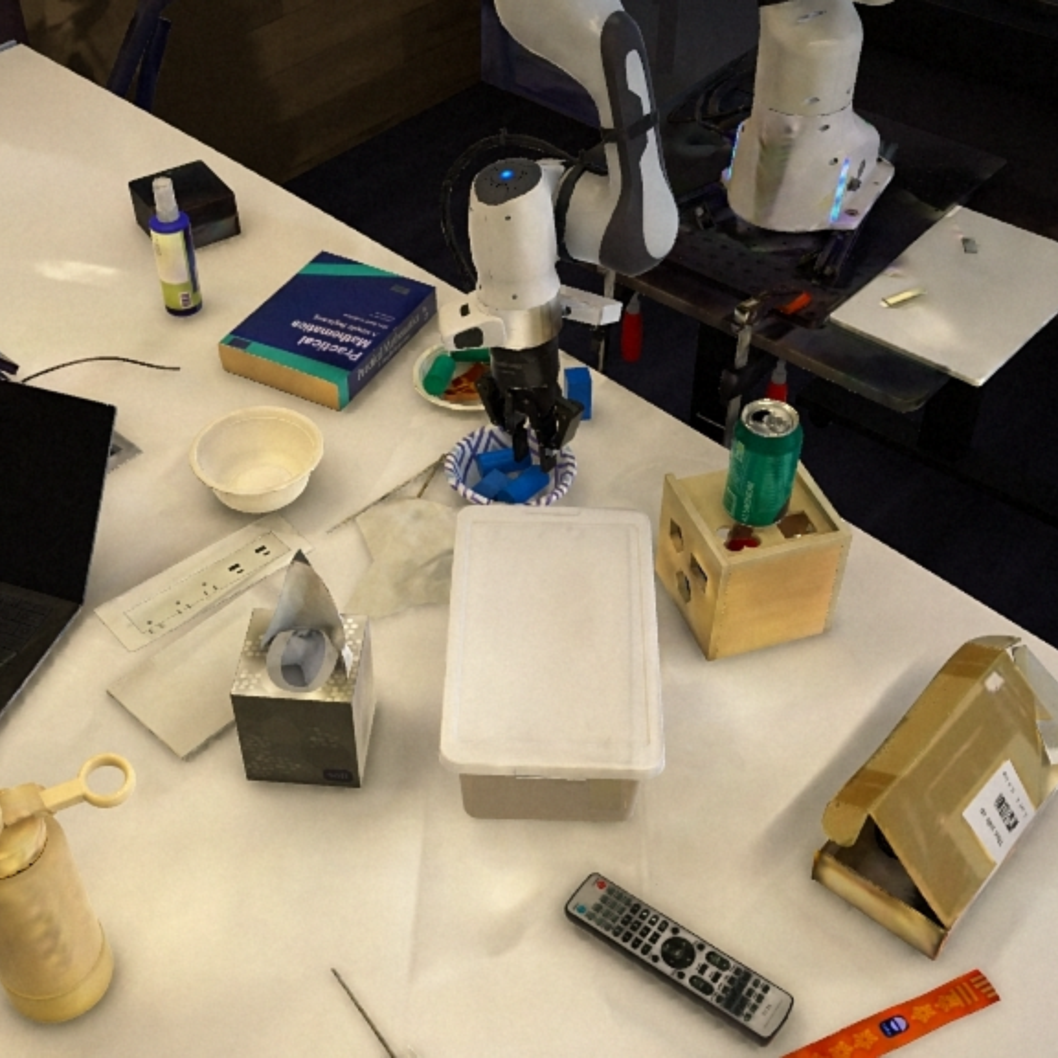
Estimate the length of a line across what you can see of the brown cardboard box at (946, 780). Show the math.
Physical size ≈ 15.0 cm
Endpoints: (888, 736), (1022, 839)
Apparent size = √((1022 - 888)² + (839 - 736)²) = 169 px
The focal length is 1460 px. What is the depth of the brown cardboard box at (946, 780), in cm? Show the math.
Depth = focal length · physical size / apparent size = 1460 · 15.0 / 169 = 129.6 cm
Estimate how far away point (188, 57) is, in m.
3.256
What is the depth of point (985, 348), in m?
1.597
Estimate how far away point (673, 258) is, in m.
1.745
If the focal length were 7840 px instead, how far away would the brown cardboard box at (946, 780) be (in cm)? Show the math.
Depth = focal length · physical size / apparent size = 7840 · 15.0 / 169 = 695.9 cm
